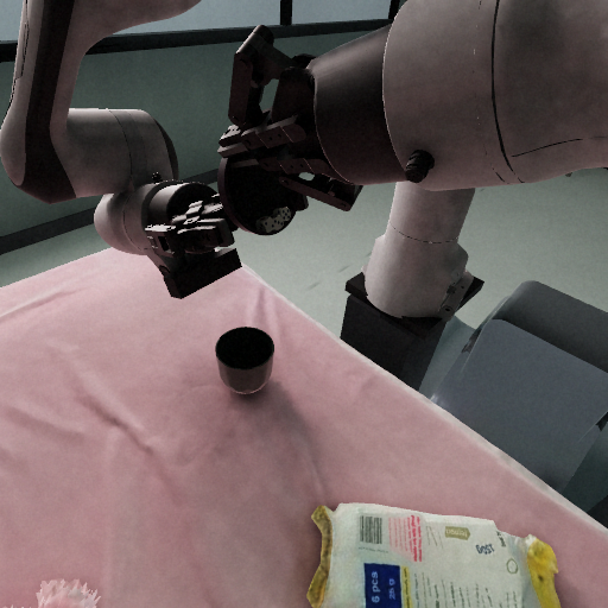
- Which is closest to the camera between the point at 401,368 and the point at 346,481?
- the point at 346,481
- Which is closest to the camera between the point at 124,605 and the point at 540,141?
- the point at 540,141
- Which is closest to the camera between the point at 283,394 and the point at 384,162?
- the point at 384,162
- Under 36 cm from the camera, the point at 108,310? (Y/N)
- N
